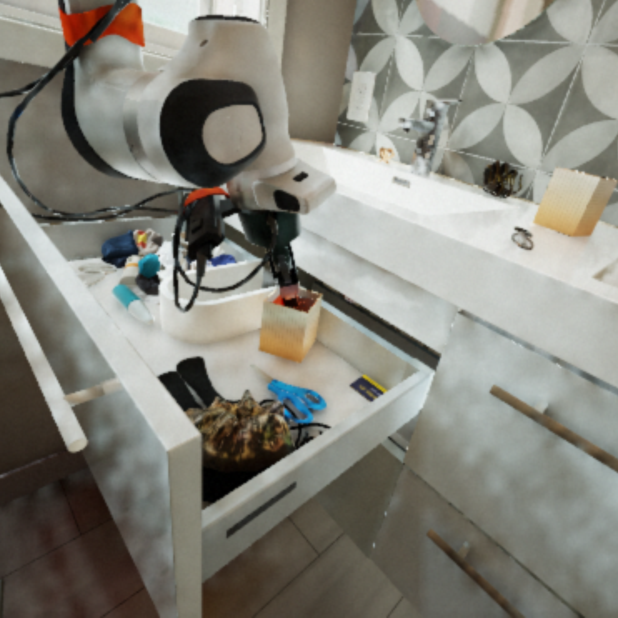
From the image, the width of the wooden box at (568,197) is estimated at nine centimetres.
The camera is separated from the small teal bottle at (124,295) by sixty-one centimetres.
